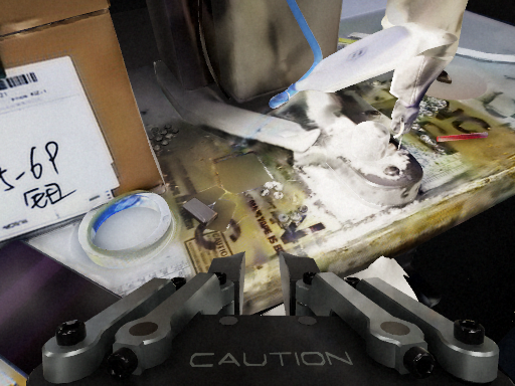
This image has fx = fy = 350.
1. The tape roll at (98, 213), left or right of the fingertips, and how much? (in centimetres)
From here, 16.7 cm to the left.
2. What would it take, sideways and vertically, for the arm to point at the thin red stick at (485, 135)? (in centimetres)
That's 28.1 cm to the right and 7.6 cm up.
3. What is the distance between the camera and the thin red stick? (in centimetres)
It's about 43.9 cm away.
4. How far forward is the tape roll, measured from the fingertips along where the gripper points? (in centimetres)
Around 17.9 cm to go.
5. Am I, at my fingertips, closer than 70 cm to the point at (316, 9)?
Yes.
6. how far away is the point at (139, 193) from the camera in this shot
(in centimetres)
Somewhere near 37.8 cm.
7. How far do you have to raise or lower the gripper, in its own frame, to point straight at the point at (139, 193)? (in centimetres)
The gripper's vertical error to the point at (139, 193), expressed in its own frame, is 1.1 cm up.
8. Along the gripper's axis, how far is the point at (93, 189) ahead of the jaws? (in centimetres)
The point at (93, 189): 17.7 cm.
